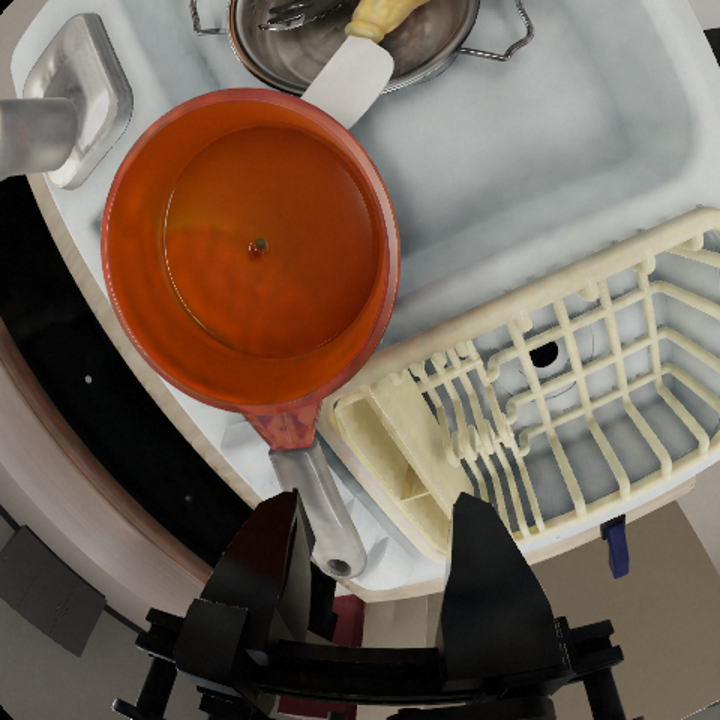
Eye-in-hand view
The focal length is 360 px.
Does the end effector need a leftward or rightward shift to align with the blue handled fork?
Left.
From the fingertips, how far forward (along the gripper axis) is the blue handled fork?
About 82 millimetres.
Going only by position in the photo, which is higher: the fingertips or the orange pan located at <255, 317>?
The orange pan located at <255, 317>.
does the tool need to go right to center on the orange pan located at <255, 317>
No.
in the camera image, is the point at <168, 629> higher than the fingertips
No.
